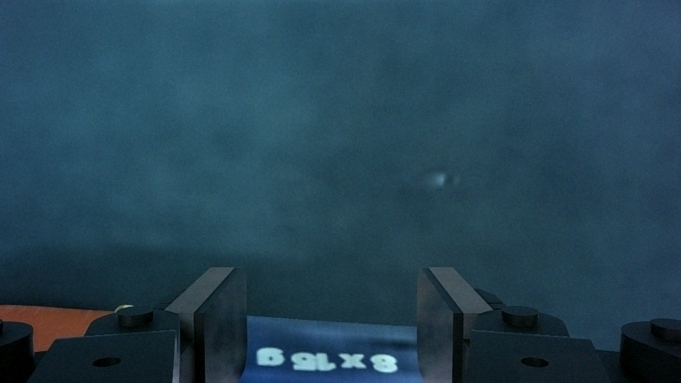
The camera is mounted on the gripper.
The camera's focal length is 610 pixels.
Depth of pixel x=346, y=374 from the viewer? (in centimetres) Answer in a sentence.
That's 13.3 cm.

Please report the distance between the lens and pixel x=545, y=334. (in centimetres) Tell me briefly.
Estimated at 8.0 cm.

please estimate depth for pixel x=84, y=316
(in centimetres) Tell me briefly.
About 23.7 cm from the camera.

